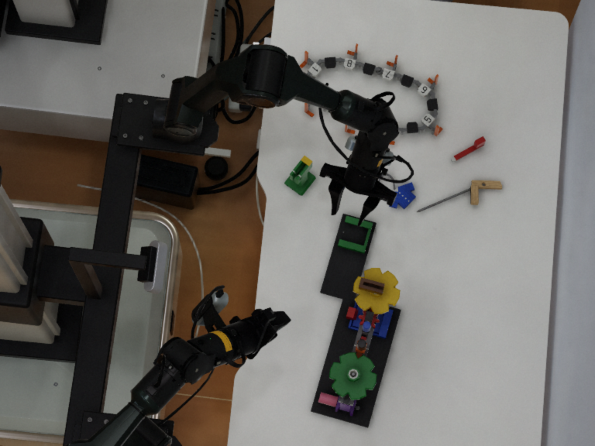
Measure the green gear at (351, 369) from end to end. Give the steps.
Actual size ≈ 8.8 cm
Endpoints: (347, 353), (359, 399)
Size in the image = sqrt((359 - 347)^2 + (399 - 353)^2) = 48 px
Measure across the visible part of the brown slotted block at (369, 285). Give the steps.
Actual size ≈ 4.7 cm
Endpoints: (359, 283), (383, 289)
Size in the image = sqrt((383 - 359)^2 + (289 - 283)^2) = 25 px
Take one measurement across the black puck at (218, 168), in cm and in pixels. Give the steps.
Actual size ≈ 5.7 cm
Endpoints: (204, 168), (228, 168)
Size in the image = 228 - 204 = 24 px
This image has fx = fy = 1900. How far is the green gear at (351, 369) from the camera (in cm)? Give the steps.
Depth = focal length * actual size / size in the image = 1900 * 8.8 / 48 = 348.3 cm
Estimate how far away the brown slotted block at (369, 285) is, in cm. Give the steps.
Depth = focal length * actual size / size in the image = 1900 * 4.7 / 25 = 357.2 cm
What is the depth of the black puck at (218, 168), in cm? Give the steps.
Depth = focal length * actual size / size in the image = 1900 * 5.7 / 24 = 451.2 cm
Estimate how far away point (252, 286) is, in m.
4.451
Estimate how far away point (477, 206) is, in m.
3.739
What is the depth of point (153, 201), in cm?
450.1
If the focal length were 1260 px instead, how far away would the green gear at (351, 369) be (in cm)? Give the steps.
Depth = focal length * actual size / size in the image = 1260 * 8.8 / 48 = 231.0 cm
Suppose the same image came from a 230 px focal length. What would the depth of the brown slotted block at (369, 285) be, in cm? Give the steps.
Depth = focal length * actual size / size in the image = 230 * 4.7 / 25 = 43.2 cm
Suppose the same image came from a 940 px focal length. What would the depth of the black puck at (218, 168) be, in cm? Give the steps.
Depth = focal length * actual size / size in the image = 940 * 5.7 / 24 = 223.2 cm
